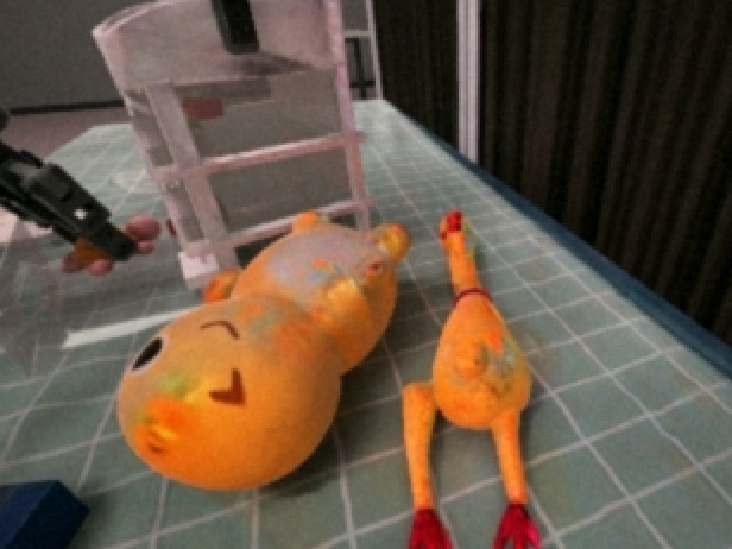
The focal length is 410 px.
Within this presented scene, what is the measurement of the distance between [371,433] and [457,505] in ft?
0.228

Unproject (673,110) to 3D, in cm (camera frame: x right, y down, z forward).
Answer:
(46.8, -25.1, 52.5)

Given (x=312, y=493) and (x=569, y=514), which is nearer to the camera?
(x=569, y=514)

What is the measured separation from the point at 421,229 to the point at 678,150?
449 mm

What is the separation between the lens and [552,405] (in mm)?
251

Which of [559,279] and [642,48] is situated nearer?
[559,279]

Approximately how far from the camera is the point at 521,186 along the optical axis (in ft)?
2.471

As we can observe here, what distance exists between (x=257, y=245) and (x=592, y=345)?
372mm

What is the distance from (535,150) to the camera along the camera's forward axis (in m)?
0.700

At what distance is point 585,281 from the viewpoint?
347mm

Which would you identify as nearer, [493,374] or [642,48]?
[493,374]

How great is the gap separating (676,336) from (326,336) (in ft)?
0.885

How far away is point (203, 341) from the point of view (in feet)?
0.696

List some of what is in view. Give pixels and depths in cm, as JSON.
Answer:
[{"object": "orange rubber chicken", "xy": [462, 381], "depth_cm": 22.8}, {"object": "plush toy", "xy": [238, 393], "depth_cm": 20.1}]

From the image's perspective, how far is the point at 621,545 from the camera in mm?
179

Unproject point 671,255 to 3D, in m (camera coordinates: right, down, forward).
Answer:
(0.548, -0.034, 0.624)

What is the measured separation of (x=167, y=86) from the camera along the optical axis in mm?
301

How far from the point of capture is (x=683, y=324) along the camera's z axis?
288 millimetres
